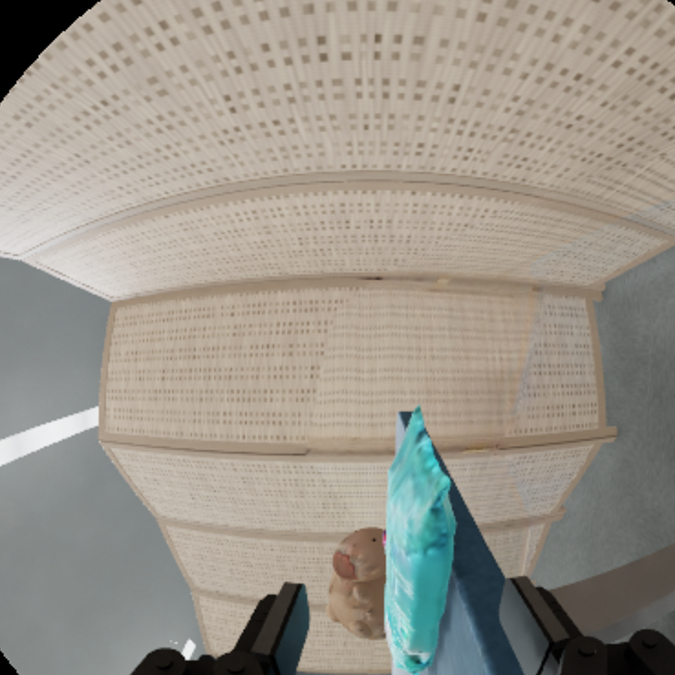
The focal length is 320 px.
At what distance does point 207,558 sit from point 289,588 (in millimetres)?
1462

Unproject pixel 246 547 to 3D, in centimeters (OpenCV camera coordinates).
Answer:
(-39.8, 81.9, 107.7)

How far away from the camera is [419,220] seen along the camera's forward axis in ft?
1.999

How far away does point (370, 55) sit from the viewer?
8.86 inches

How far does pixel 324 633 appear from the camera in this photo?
1.063 meters

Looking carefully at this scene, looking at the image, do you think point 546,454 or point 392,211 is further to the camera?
point 546,454

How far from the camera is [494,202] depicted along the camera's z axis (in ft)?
1.680

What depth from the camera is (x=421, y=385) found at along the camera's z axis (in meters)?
0.823

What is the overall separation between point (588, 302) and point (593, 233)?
1.336ft

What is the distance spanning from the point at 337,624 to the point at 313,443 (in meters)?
1.059

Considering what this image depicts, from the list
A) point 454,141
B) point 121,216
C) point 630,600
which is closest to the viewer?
point 630,600

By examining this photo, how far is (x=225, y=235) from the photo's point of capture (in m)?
0.669

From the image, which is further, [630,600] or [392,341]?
[392,341]

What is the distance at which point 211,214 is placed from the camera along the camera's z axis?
58.5cm

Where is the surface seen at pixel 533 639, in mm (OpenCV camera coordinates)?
(52, 83, 49)

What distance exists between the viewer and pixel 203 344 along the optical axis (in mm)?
916

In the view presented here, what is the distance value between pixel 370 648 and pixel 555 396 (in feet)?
4.646
